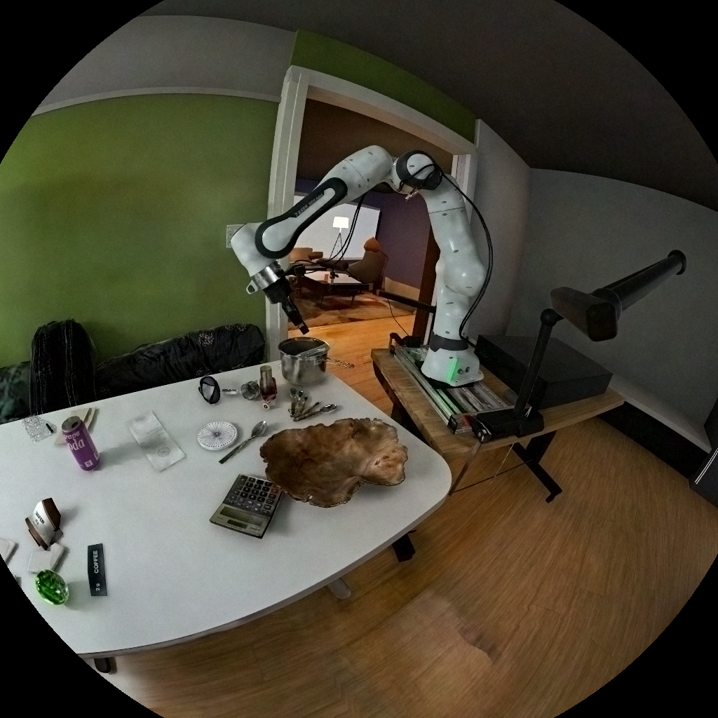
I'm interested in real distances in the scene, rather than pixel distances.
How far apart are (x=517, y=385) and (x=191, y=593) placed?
110.2 centimetres

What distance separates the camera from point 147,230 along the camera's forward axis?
3.135 ft

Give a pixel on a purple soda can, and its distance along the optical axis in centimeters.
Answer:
(73, 438), 36.2 centimeters

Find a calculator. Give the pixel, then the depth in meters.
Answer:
[240, 510], 0.428 meters

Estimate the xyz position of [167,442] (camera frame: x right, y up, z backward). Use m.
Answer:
(-0.471, -0.204, -0.559)

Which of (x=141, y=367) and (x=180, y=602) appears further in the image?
(x=141, y=367)

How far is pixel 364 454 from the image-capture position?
60.6cm

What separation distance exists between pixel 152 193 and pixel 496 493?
7.765 ft

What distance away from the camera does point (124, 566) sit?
26.3 cm

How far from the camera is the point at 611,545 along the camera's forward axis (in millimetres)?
884

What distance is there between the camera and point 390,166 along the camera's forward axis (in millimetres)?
612

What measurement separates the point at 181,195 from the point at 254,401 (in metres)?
1.07

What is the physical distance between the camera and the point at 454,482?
1.44m

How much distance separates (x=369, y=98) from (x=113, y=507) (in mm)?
2124

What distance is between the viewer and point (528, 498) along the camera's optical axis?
1306 mm

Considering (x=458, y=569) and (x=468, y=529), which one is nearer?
(x=458, y=569)

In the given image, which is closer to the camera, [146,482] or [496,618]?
[146,482]

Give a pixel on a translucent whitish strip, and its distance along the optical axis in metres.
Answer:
[153,434], 0.570 metres

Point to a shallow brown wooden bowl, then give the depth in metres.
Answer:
(320, 455), 0.601 metres

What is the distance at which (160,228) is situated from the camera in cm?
99.4

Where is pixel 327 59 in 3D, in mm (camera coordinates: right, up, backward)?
(-184, 1727, -949)

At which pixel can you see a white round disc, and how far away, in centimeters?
(211, 437), 59.8 centimeters

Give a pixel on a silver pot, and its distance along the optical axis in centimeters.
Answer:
(289, 346), 96.1 centimeters
